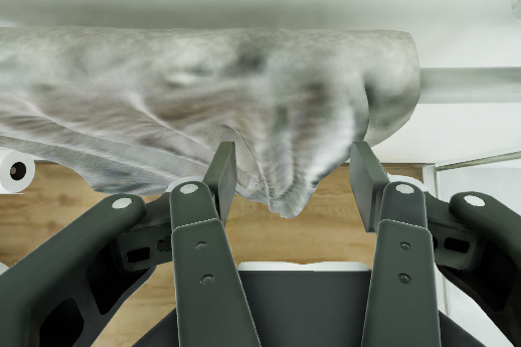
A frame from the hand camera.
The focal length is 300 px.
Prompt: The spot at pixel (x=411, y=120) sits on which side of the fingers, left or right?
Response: My answer: right.

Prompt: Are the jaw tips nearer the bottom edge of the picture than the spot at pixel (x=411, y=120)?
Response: Yes.

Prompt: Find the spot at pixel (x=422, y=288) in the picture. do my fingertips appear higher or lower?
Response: The fingertips are higher in the picture.

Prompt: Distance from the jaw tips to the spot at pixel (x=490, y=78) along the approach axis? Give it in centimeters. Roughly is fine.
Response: It's 2 cm.

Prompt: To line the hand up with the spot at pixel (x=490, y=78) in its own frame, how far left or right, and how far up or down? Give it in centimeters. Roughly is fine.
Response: To line the gripper up with the spot at pixel (x=490, y=78) in its own frame, it should move 10 cm right and 3 cm up.

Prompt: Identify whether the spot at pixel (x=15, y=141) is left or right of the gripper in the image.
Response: Left, no doubt.

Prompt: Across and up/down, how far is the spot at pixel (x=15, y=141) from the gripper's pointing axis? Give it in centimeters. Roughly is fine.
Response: The alignment correction needed for the spot at pixel (x=15, y=141) in the gripper's frame is 22 cm left and 3 cm down.

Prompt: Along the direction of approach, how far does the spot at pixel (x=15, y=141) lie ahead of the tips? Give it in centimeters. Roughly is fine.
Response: Looks like 9 cm.

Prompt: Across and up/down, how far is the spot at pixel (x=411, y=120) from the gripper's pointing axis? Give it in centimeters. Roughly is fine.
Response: The alignment correction needed for the spot at pixel (x=411, y=120) in the gripper frame is 20 cm right and 10 cm down.

